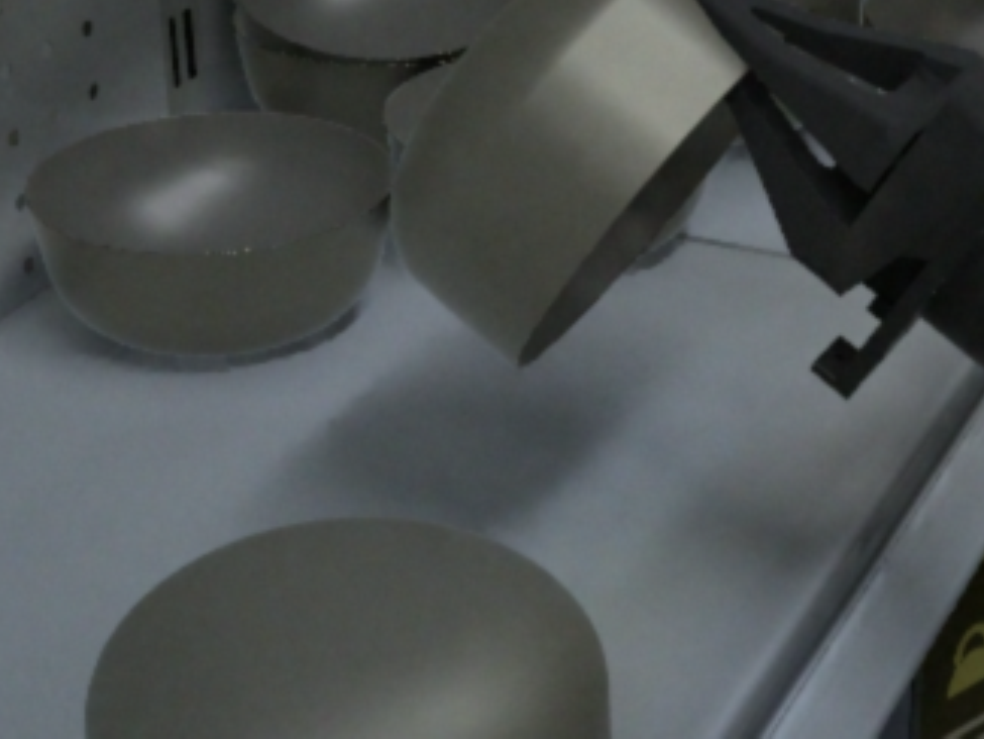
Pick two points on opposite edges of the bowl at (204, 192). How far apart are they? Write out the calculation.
Actual span ≈ 11.5 cm
Edge pixels: (37, 234), (387, 234)
Span in pixels = 387 − 37 = 350 px
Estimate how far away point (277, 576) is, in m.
0.65
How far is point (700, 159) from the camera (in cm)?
81.5
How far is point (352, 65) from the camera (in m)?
1.01
